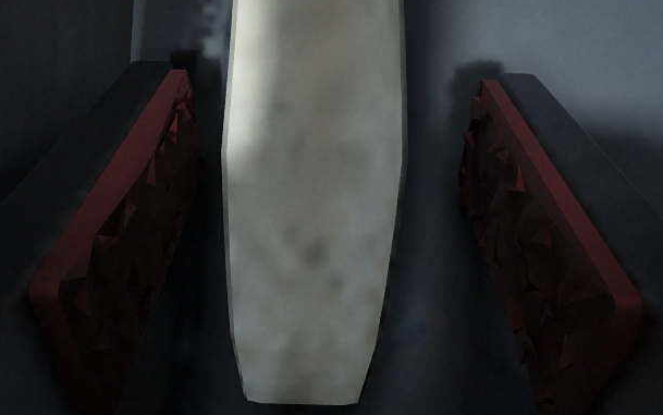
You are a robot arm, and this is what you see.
Given point 136,83 and point 491,13, return the one closer to the camera.
Point 136,83
Please tell me the depth of point 71,97 as seen from the camera.
6.5 cm
At what distance from the camera does point 308,34 appear?
5.9 cm
Quick check: how far is point 531,21 from point 259,119?
5.1 cm
How far is point 259,119 from where the picture was taken?
5.9 cm
What depth would a depth sensor at the camera report for point 531,21?
8.2 cm
Camera-to-point 463,278 range?
8.4 cm
